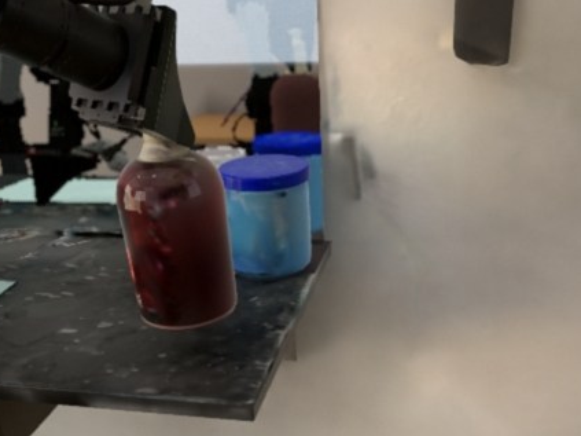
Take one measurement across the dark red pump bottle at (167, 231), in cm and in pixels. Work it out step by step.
Actual size: about 9.6 cm
Endpoints: (123, 237), (227, 224)
Size in the image = sqrt((227 - 123)^2 + (237 - 224)^2) = 105 px
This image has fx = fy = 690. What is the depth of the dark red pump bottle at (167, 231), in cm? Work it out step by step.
Depth = focal length * actual size / size in the image = 690 * 9.6 / 105 = 63.1 cm
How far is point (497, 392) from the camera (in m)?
1.016
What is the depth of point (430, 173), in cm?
90.5
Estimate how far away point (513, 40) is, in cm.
81.9
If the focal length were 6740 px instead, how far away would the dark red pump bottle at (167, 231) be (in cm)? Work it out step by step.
Depth = focal length * actual size / size in the image = 6740 * 9.6 / 105 = 616.2 cm
